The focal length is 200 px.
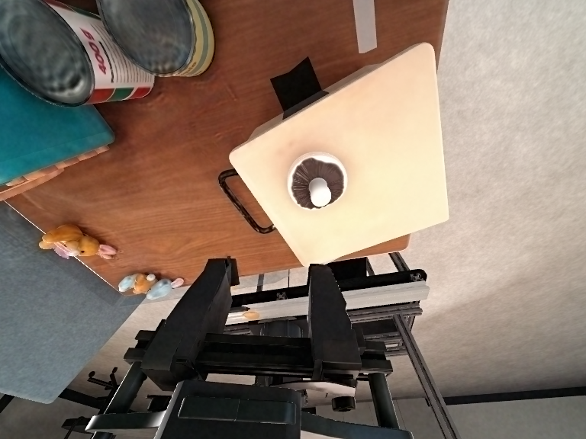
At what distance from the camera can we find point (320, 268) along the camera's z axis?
0.100 metres

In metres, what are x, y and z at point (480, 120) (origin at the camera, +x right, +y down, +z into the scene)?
(0.794, -0.419, 0.833)

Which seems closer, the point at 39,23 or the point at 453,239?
the point at 39,23

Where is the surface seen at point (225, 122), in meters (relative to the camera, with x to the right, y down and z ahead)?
(-0.079, -0.114, 0.230)

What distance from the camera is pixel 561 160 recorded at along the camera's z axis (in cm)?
94.0

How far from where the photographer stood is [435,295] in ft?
5.191

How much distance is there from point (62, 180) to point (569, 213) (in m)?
2.080

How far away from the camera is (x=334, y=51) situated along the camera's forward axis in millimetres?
194

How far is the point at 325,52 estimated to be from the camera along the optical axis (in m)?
0.195

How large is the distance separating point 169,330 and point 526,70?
1.279m

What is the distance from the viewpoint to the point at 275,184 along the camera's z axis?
0.543 feet

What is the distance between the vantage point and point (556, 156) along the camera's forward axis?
929 millimetres

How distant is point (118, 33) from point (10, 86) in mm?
88

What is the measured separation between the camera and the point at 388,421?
0.062m

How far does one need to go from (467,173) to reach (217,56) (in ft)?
3.996

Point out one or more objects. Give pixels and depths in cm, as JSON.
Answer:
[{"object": "light wooden drawer box", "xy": [401, 187], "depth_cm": 16.9}, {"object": "light blue plush toy", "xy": [148, 283], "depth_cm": 37.2}, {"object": "toy bunny", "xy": [67, 244], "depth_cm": 29.4}]

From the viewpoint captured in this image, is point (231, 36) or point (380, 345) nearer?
point (380, 345)

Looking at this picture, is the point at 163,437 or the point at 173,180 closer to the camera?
the point at 163,437
